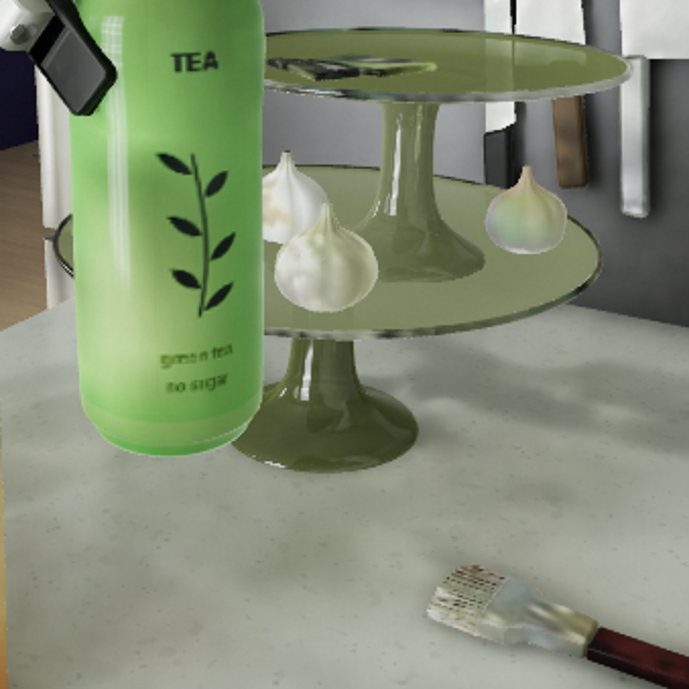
is the green glass cake stand seen at [568, 66] closer than 0.48 m to the camera no
is point [86, 314] closer than 0.2 m to the camera no
is point [122, 472] closer than 0.4 m to the camera no
is the pastry brush seen at [527, 620] closer than 0.3 m to the camera no
is the green bottle seen at [179, 246] closer than 0.2 m to the camera no
is point [273, 344] closer than 1.4 m to the camera yes
In this picture, how far from the camera is point [214, 655]? 0.492 m
Please tell me the depth of point [240, 413] as seen from the camera. 0.409 m
